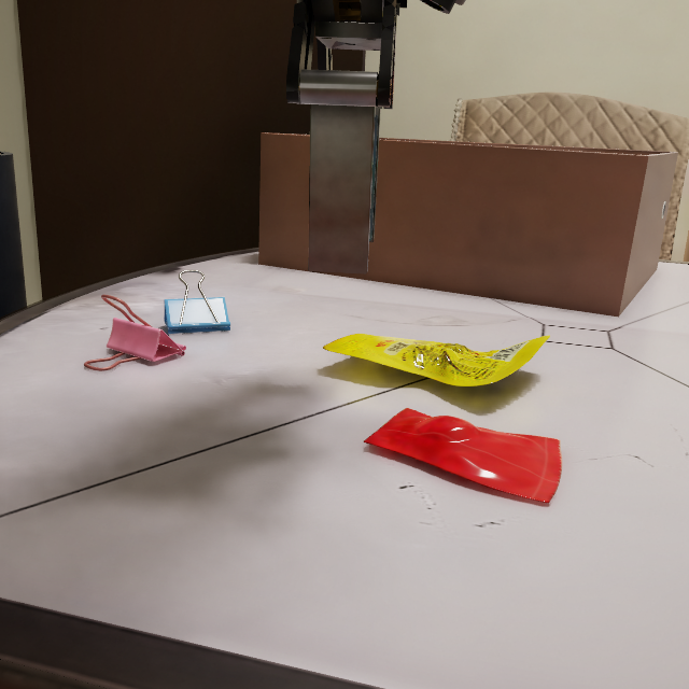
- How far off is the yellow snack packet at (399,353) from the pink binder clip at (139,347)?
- about 14.8cm
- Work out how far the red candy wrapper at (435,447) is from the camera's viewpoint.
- about 29.6cm
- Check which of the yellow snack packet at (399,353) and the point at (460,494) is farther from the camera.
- the yellow snack packet at (399,353)
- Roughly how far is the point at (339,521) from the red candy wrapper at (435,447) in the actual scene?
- about 6.2cm
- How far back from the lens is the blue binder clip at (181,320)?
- about 46.5cm
